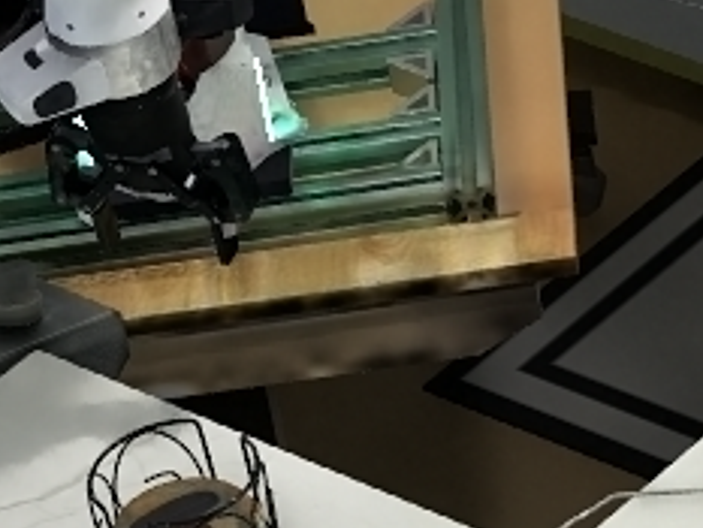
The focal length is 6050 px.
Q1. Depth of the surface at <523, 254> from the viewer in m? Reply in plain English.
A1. 4.78 metres, roughly.

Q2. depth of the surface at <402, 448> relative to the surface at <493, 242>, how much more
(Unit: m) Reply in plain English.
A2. 0.99 metres farther.

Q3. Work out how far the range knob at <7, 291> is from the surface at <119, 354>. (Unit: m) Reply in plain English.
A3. Roughly 0.10 metres.

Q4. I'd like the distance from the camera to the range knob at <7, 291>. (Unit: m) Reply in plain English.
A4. The depth is 4.46 metres.

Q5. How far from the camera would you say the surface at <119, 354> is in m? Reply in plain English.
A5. Estimated at 4.50 metres.

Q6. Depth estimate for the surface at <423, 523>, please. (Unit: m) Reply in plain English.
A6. 4.18 metres or so.

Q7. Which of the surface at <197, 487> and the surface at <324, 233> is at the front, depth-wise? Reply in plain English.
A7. The nearer one is the surface at <197, 487>.

